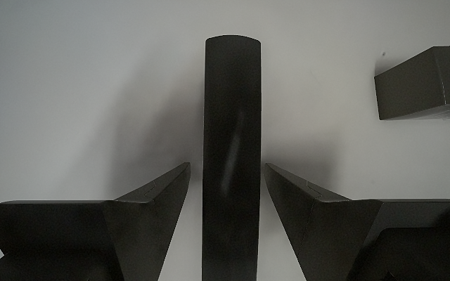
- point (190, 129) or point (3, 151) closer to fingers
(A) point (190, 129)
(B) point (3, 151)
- A
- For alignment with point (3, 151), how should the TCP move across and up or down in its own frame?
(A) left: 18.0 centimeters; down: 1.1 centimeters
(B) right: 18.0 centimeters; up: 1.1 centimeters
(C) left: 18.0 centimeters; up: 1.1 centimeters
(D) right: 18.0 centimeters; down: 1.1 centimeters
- C
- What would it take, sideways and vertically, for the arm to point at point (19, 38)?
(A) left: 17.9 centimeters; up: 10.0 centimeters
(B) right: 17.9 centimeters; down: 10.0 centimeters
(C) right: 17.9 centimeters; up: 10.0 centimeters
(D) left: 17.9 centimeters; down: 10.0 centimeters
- A
